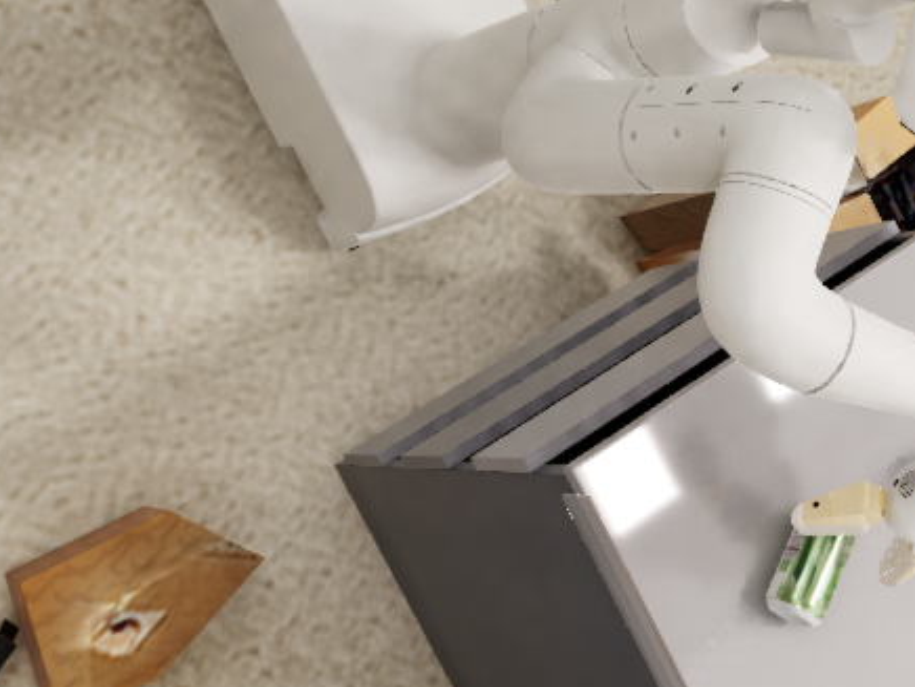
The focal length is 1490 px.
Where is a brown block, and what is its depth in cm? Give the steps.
Location: (118, 606)
Edge pixels: (27, 652), (245, 546)
Size in pixels = sqrt((245 - 27)^2 + (652 - 546)^2) = 242 px
Physical size: about 30.9 cm
Distance from the camera = focal length * physical size / size in pixels = 1490 * 30.9 / 242 = 190.3 cm
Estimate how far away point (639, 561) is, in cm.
155.7
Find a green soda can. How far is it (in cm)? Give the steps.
Location: (800, 572)
Edge pixels: (780, 562), (837, 584)
Size in pixels = sqrt((837 - 780)^2 + (584 - 562)^2) = 61 px
Physical size: about 6.4 cm
Distance from the camera = focal length * physical size / size in pixels = 1490 * 6.4 / 61 = 156.3 cm
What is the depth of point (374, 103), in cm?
206.0
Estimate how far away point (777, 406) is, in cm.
165.6
